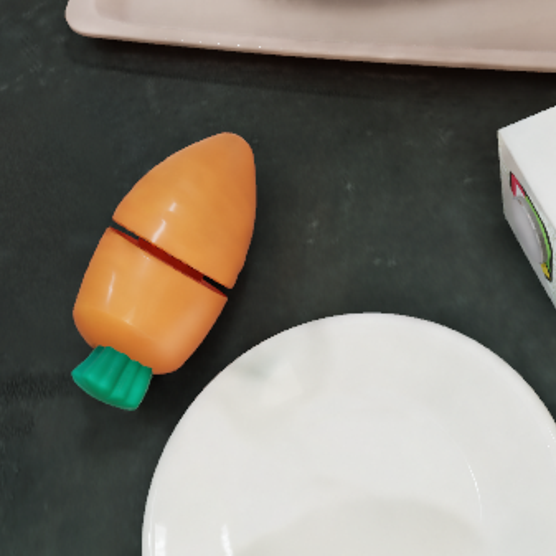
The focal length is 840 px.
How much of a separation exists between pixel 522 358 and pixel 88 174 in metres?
0.152

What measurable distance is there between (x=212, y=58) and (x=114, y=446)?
138mm

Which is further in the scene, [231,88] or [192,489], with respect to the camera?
[231,88]

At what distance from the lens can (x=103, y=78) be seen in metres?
0.300

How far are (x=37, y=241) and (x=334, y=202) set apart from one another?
3.75 inches

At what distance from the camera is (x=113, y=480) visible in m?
0.220

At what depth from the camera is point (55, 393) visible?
238 millimetres

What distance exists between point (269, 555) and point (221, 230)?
0.081m

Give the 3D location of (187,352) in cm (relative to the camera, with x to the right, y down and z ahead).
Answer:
(-2.3, 1.9, 21.6)

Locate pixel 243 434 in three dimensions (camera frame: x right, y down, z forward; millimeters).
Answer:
(-9, 39, 210)

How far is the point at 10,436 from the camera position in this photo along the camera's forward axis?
235 millimetres

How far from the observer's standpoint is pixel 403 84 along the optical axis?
26.1 cm

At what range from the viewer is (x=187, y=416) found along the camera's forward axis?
0.692ft

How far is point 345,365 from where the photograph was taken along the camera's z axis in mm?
211

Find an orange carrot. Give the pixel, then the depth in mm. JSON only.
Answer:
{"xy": [126, 325], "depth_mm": 204}

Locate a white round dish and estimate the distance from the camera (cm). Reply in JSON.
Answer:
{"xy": [348, 550], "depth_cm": 19.1}

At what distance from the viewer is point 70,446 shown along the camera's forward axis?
0.228 meters

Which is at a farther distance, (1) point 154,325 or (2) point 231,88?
(2) point 231,88
